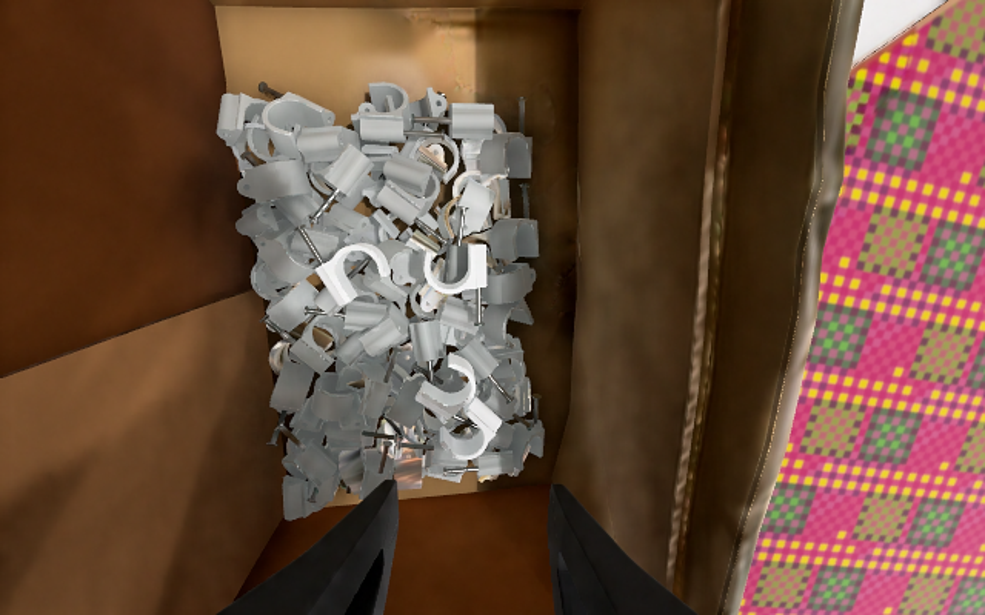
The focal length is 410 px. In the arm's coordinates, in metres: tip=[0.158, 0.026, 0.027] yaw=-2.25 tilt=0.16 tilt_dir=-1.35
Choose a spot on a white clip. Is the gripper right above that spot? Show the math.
White clip: at (484, 420)
Where the gripper would land: (464, 405)
Error right in the image: about 0.008 m
Error up in the image: about -0.007 m
Image right, in the arm's axes = (cos(yaw), sin(yaw)) = (cos(-2.25), sin(-2.25)) = (-0.628, -0.778)
Image up, in the arm's axes = (-sin(yaw), cos(yaw)) = (0.778, -0.628)
Move = error right * image right + error up * image up = 0.008 * (-0.628, -0.778) + (-0.007) * (0.778, -0.628) = (-0.010, -0.002) m
Target = tip + move = (0.158, 0.026) + (-0.010, -0.002) = (0.148, 0.024) m
Distance to move = sqrt((-0.010)^2 + (-0.002)^2) = 0.010 m
Lined up (within 0.02 m)? 0.010 < 0.02, so yes
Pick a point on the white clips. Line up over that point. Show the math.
White clips: at (347, 402)
Where the gripper would land: (464, 405)
Error right in the image: about -0.047 m
Error up in the image: about -0.006 m
Image right, in the arm's axes = (cos(yaw), sin(yaw)) = (cos(-2.25), sin(-2.25)) = (-0.628, -0.778)
Image up, in the arm's axes = (-sin(yaw), cos(yaw)) = (0.778, -0.628)
Move = error right * image right + error up * image up = -0.047 * (-0.628, -0.778) + (-0.006) * (0.778, -0.628) = (0.025, 0.040) m
Target = tip + move = (0.158, 0.026) + (0.025, 0.040) = (0.183, 0.066) m
Distance to move = sqrt(0.025^2 + 0.040^2) = 0.047 m
Lined up to begin with (within 0.02 m)? 0.047 >= 0.02, so no
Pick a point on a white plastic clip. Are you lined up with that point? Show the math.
White plastic clip: at (476, 255)
Where the gripper would land: (464, 405)
Error right in the image: about 0.003 m
Error up in the image: about 0.057 m
Image right, in the arm's axes = (cos(yaw), sin(yaw)) = (cos(-2.25), sin(-2.25)) = (-0.628, -0.778)
Image up, in the arm's axes = (-sin(yaw), cos(yaw)) = (0.778, -0.628)
Move = error right * image right + error up * image up = 0.003 * (-0.628, -0.778) + 0.057 * (0.778, -0.628) = (0.042, -0.038) m
Target = tip + move = (0.158, 0.026) + (0.042, -0.038) = (0.200, -0.012) m
Distance to move = sqrt(0.042^2 + (-0.038)^2) = 0.057 m
Lined up (within 0.02 m)? 0.057 >= 0.02, so no
